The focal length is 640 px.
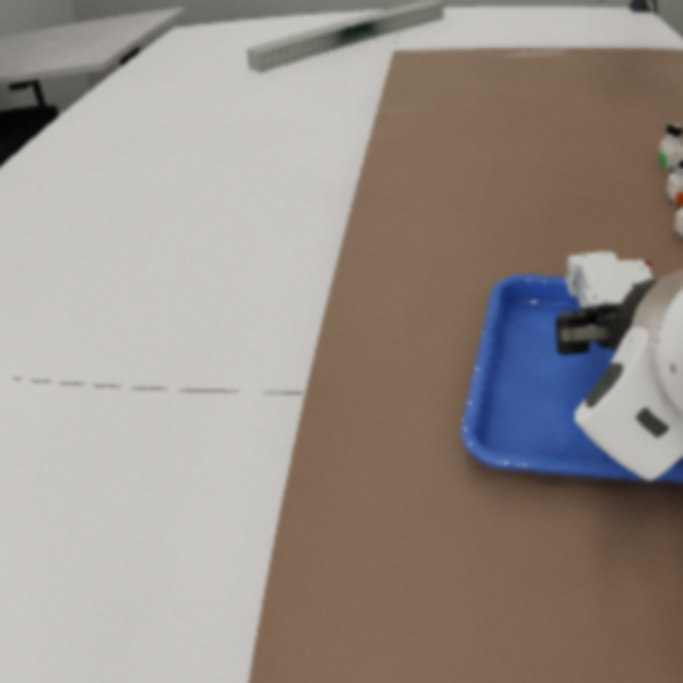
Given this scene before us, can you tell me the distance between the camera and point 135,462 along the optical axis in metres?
0.60

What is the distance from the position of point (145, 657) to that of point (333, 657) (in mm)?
147

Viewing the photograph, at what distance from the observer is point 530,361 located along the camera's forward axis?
629 millimetres

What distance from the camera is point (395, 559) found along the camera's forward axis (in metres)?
0.49

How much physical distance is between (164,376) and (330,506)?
0.835 feet

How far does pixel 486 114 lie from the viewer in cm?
110.0

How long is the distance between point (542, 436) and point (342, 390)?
200 mm

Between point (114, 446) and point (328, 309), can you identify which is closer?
point (114, 446)

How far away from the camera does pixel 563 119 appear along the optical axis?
105.4 cm

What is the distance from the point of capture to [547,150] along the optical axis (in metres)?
0.97

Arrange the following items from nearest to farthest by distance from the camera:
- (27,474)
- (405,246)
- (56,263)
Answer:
(27,474) < (405,246) < (56,263)

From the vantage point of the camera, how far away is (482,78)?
1247 mm

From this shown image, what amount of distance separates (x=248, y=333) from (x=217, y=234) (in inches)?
9.01

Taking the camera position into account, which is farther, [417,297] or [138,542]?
[417,297]

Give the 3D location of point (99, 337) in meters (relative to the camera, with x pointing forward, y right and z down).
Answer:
(0.750, -0.296, 0.004)

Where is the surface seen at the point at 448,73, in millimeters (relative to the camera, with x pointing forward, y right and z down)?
(1288, 226, -582)

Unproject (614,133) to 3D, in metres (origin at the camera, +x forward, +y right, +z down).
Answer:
(0.992, 0.472, -0.355)

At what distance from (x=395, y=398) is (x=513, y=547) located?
0.20 metres

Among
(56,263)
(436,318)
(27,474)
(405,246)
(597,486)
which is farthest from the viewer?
(56,263)

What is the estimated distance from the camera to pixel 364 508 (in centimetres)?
53.5

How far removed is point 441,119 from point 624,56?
23.06 inches

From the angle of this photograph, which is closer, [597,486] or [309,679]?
[309,679]

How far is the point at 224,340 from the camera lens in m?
0.72
